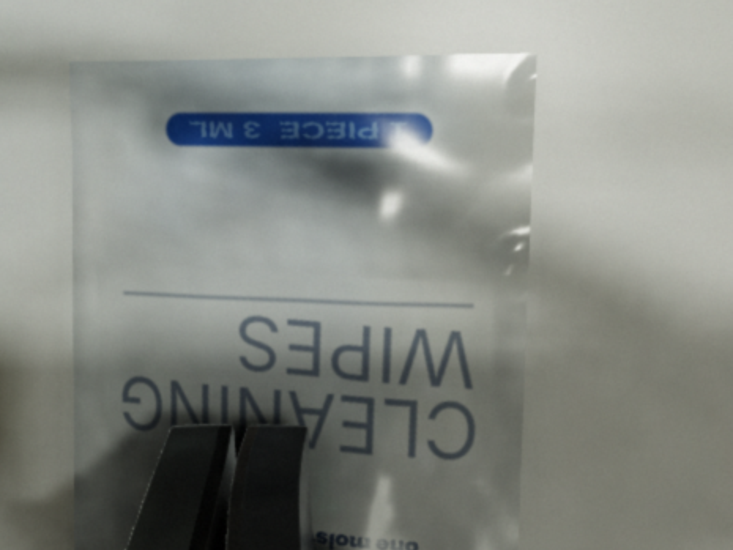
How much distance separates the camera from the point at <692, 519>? Around 8.8 centimetres
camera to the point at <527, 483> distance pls Around 9.1 centimetres
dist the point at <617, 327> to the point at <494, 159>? Around 2.4 centimetres
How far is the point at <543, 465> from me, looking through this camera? Around 9.0 centimetres
